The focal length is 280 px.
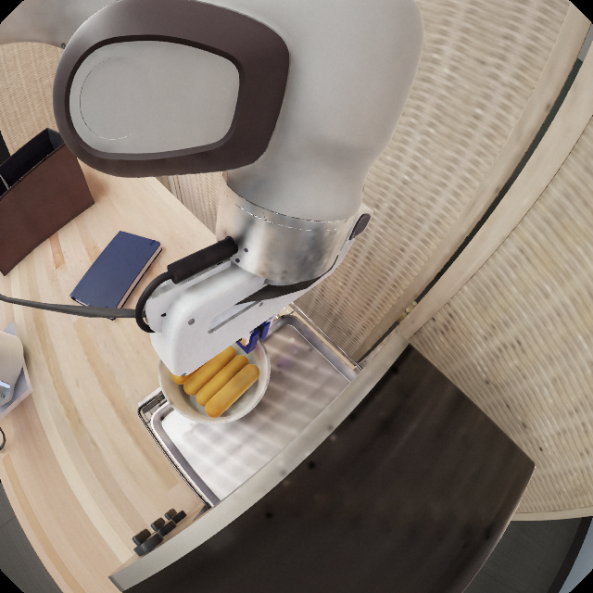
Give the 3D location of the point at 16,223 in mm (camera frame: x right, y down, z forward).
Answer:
(-766, -199, 461)

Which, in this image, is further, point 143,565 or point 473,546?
point 473,546

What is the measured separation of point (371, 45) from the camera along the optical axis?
0.073m

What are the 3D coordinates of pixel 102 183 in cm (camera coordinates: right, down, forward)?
(-66.3, -38.4, 73.2)

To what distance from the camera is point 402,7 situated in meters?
0.061

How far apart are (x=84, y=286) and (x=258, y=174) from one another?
58.6 cm

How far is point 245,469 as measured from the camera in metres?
0.278

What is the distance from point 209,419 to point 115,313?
0.534 ft

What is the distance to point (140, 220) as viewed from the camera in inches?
25.33

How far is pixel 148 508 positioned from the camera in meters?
0.309

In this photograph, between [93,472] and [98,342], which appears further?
[98,342]

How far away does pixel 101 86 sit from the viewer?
62 millimetres

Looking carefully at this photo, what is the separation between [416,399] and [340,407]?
0.080m

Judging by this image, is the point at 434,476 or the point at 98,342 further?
the point at 98,342

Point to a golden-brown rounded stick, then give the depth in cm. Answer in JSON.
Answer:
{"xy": [242, 359], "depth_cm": 28.8}

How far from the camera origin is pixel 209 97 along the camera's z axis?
7.5cm

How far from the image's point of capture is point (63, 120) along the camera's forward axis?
0.068 meters

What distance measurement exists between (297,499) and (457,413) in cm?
18.0

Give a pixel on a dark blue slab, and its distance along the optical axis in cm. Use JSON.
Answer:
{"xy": [116, 282], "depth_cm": 50.9}
